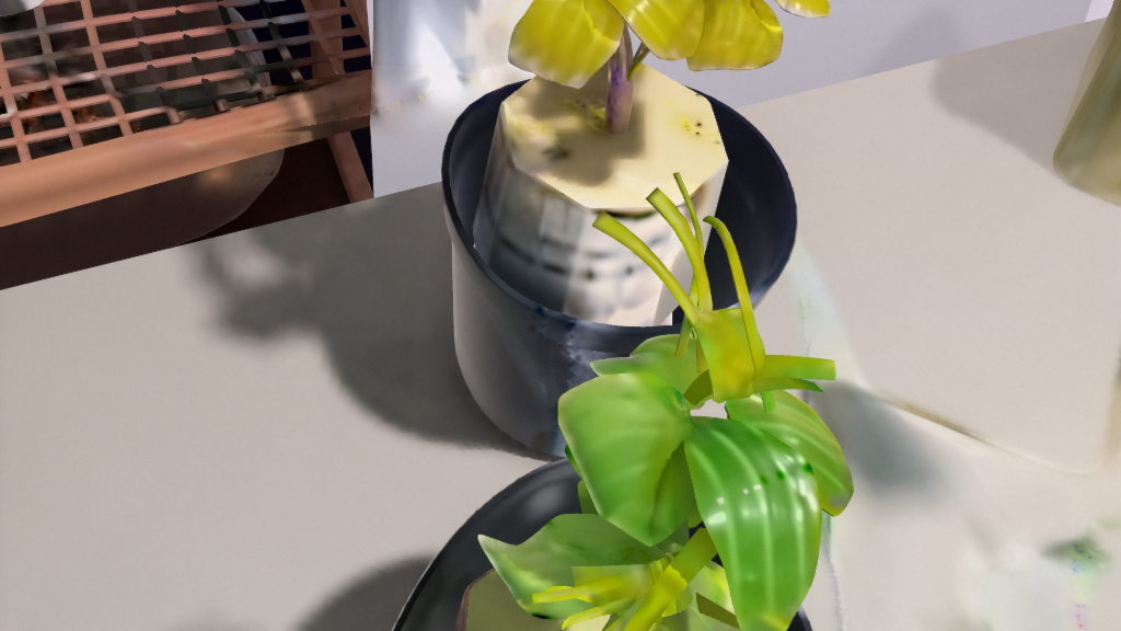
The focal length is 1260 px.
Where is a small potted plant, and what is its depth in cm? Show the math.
Pixel: (786, 452)
Opposite edges: (559, 399), (847, 504)
Span in the image = sqrt((847 - 559)**2 + (504 - 399)**2) = 307 px
Actual span ~ 4.2 cm
Depth = focal length * actual span / span in the image = 1260 * 4.2 / 307 = 17.2 cm
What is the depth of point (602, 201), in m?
0.286
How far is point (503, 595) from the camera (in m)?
0.230
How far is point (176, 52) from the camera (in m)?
0.600
